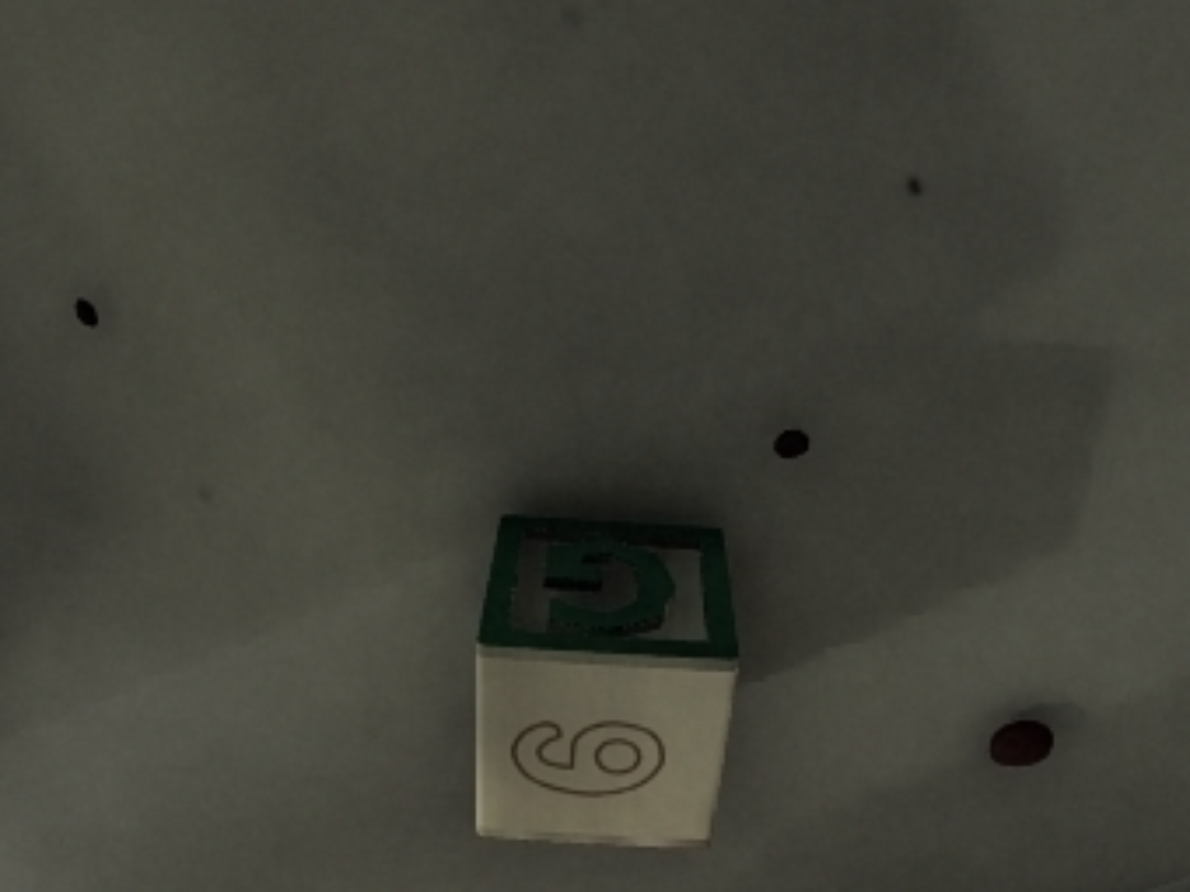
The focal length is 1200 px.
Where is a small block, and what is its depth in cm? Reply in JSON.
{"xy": [582, 662], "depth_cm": 13.1}
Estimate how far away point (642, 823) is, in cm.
14.2
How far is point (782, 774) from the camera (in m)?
0.177
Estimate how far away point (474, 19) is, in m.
0.128
